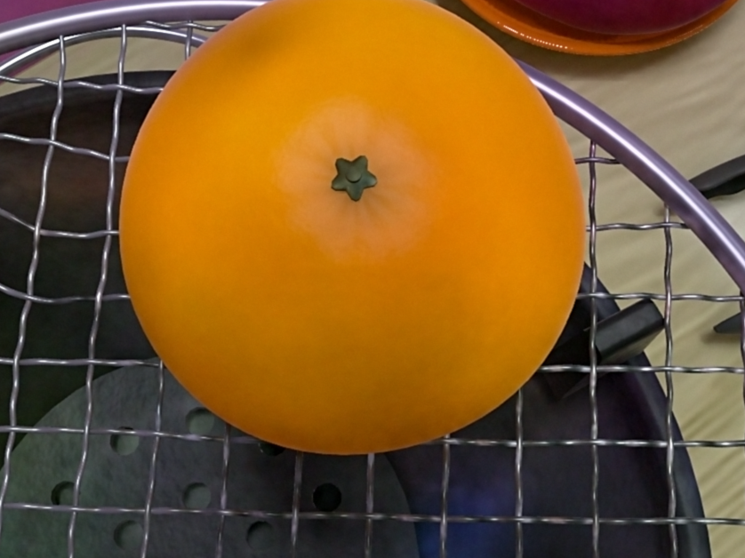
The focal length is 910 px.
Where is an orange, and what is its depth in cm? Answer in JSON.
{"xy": [261, 201], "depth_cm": 12.3}
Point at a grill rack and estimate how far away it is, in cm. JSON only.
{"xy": [156, 15], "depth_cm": 19.1}
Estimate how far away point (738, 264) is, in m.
0.173
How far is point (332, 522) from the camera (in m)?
0.251
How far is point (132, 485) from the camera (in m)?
0.253
